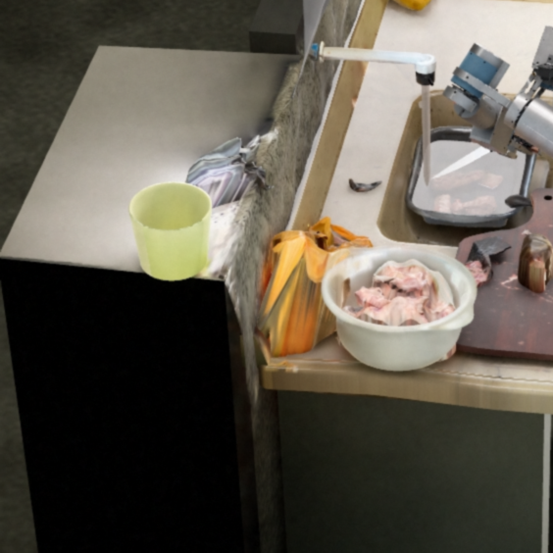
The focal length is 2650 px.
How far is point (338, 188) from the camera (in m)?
4.833
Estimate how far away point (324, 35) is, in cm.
485.4
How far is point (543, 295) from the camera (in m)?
4.529
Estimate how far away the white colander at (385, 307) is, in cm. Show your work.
True size ≈ 23.8 cm
Edges: (328, 307), (473, 307)
Apparent size = 473 - 328 = 145 px
Depth = focal length * true size / apparent size = 2650 * 23.8 / 145 = 435.0 cm
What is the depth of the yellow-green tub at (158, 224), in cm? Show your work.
True size ≈ 16.0 cm
Edges: (170, 182), (170, 280)
Apparent size = 280 - 182 = 98 px
Depth = focal length * true size / apparent size = 2650 * 16.0 / 98 = 432.7 cm
